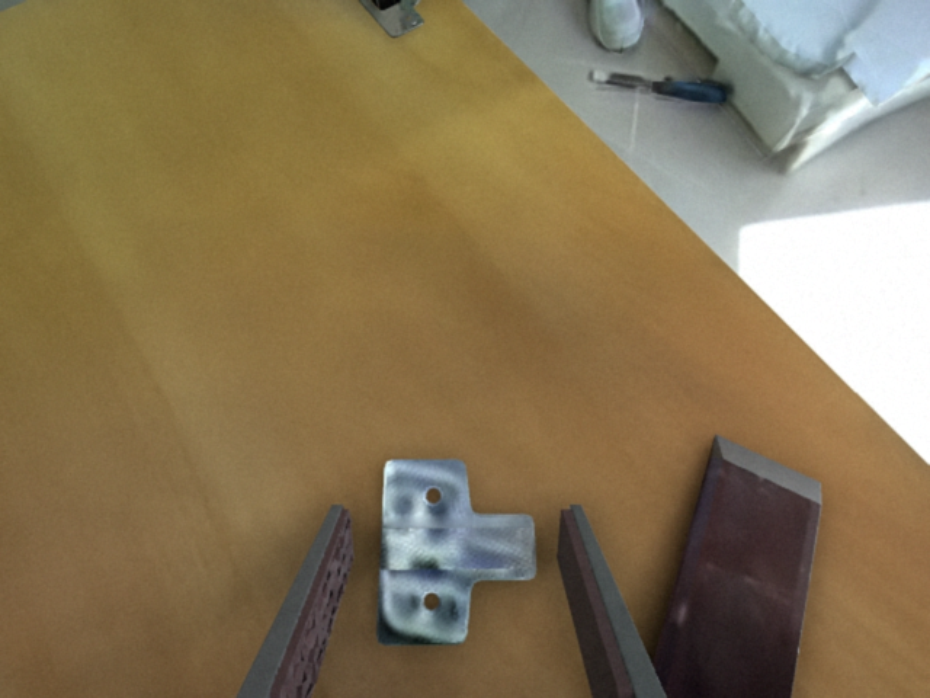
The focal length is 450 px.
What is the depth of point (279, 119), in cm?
20.1
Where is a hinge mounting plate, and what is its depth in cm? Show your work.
Location: (439, 543)
Endpoints: (380, 552), (536, 552)
Span in pixels = 536 - 380 = 156 px
Real span ≈ 5.0 cm
Depth = focal length · real span / span in pixels = 450 · 5.0 / 156 = 14.4 cm
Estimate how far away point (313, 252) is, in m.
0.181
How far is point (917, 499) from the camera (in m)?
0.155
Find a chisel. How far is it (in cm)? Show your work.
Location: (676, 90)
Endpoints: (596, 79), (726, 95)
Span in pixels = √((726 - 596)² + (95 - 79)²) = 131 px
Real span ≈ 23.1 cm
Depth = focal length · real span / span in pixels = 450 · 23.1 / 131 = 79.4 cm
